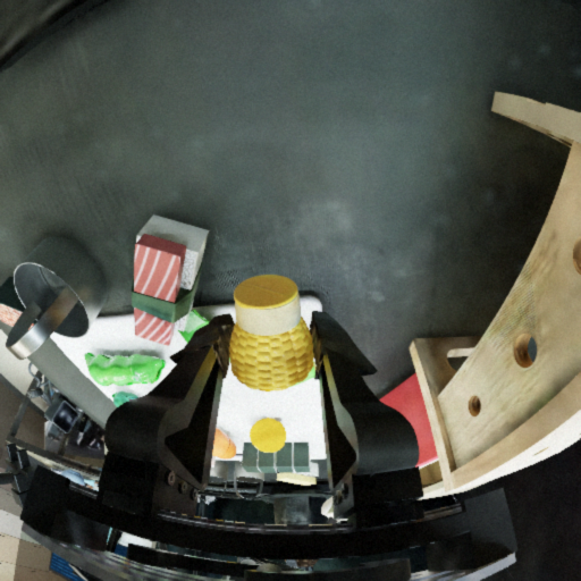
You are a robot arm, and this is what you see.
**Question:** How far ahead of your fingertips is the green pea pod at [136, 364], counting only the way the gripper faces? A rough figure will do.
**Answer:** 3 centimeters

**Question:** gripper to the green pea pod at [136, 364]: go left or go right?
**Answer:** Left

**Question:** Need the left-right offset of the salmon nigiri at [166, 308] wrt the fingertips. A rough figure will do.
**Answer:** 6 centimeters to the left

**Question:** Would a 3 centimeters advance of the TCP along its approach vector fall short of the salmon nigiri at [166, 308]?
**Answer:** Nope

